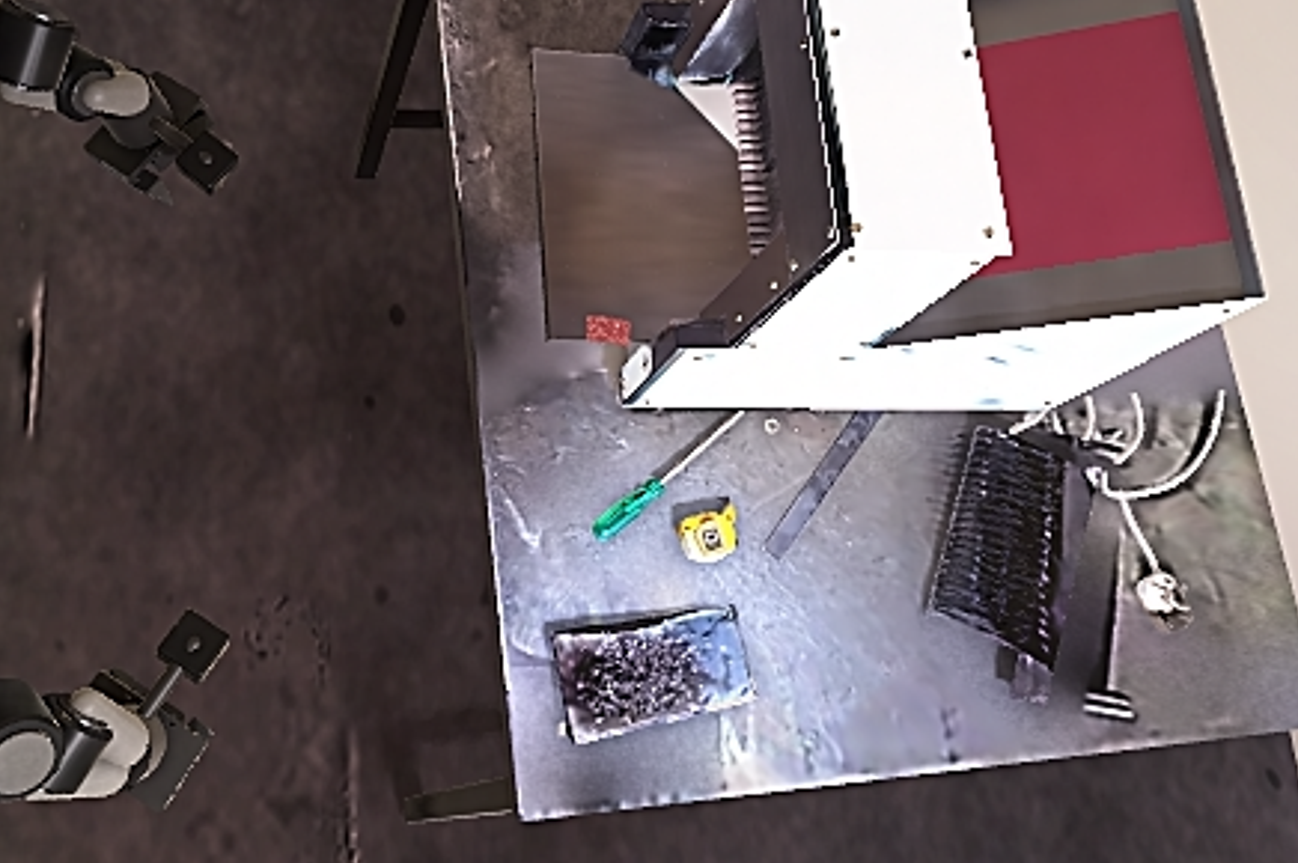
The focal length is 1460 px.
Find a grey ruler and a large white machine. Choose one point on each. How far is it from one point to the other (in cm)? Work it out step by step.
Grey ruler: pixel (808, 498), depth ~ 159.6 cm
Large white machine: pixel (1001, 123), depth ~ 150.0 cm
Offset across the image ~ 43.5 cm
Depth offset = 159.6 - 150.0 = 9.6 cm
Distance = sqrt(offset across the image**2 + depth offset**2) = sqrt(43.5**2 + 9.6**2) = 44.5 cm
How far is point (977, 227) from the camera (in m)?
1.21
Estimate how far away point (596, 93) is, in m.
1.54
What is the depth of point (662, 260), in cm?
149.8
